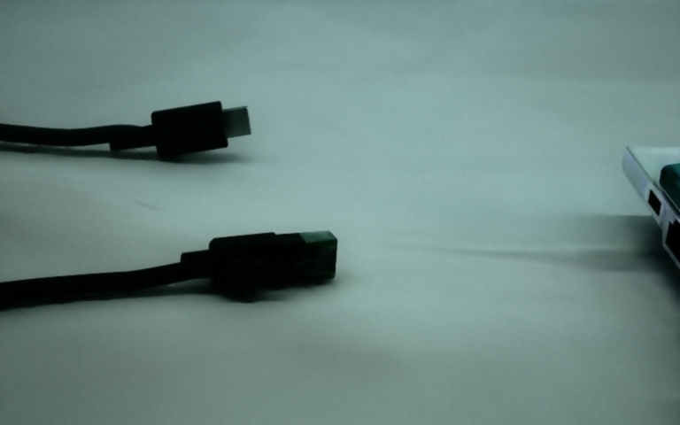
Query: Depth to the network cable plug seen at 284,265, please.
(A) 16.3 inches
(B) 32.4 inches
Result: A
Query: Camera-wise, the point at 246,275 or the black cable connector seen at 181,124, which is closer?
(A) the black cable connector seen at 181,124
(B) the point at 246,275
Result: B
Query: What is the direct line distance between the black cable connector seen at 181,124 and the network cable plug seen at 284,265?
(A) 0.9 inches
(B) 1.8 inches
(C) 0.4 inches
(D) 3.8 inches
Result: D
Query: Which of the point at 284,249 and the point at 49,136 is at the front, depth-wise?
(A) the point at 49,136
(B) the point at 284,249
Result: B
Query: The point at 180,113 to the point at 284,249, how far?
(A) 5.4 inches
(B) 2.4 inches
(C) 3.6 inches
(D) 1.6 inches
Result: C
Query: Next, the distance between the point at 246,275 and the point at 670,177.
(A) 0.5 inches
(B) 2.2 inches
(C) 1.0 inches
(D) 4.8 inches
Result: D
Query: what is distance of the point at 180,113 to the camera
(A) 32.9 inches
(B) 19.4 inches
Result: B
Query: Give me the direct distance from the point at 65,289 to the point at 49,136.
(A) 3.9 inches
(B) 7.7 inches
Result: A
